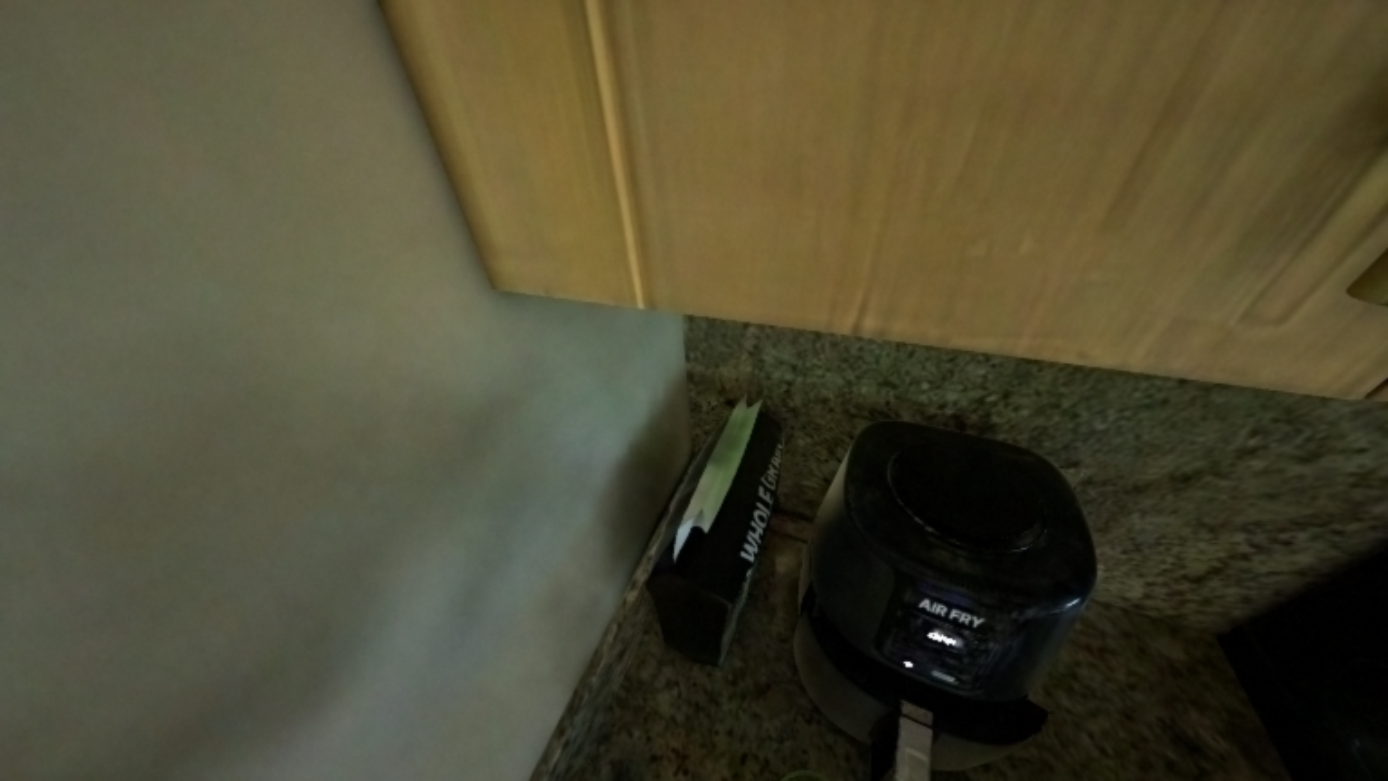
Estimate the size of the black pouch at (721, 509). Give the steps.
Actual size ≈ 38.8 cm
Edge pixels: (675, 650), (758, 401)
Size in the image = √((758 - 675)² + (650 - 401)²) = 262 px
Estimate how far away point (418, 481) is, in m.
0.252
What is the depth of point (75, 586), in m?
0.139
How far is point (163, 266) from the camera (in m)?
0.144
